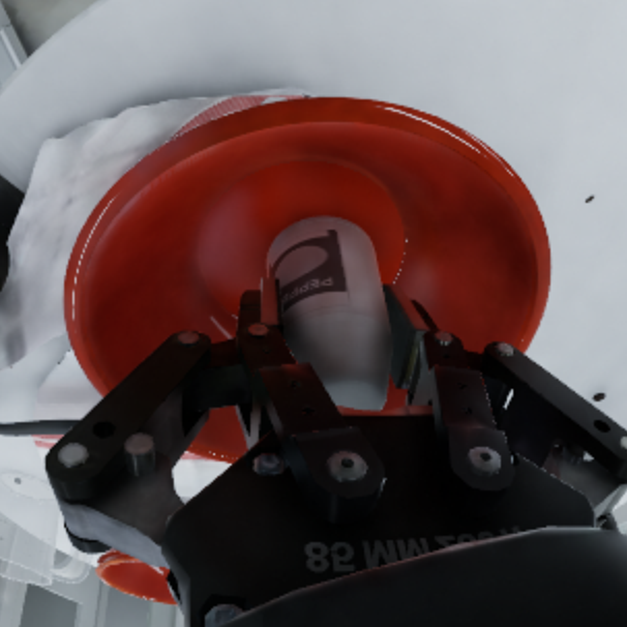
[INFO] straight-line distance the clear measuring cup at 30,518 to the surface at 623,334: 475 mm
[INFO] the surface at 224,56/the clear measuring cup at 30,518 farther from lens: The clear measuring cup at 30,518
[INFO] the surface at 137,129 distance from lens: 147 mm
